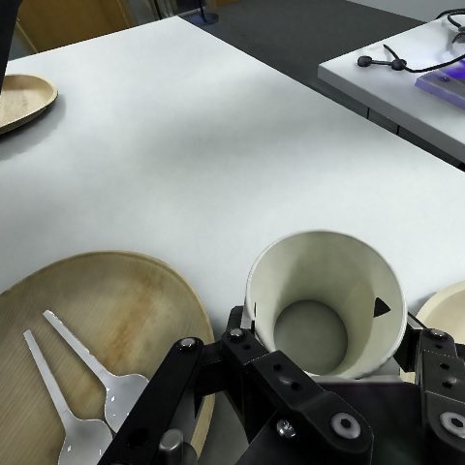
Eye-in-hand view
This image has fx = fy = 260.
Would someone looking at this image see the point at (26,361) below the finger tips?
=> Yes.
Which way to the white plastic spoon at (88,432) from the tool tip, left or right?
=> Left.
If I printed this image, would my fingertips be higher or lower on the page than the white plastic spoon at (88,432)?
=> Higher.
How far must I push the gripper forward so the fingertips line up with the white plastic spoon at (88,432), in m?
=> 0.029 meters.
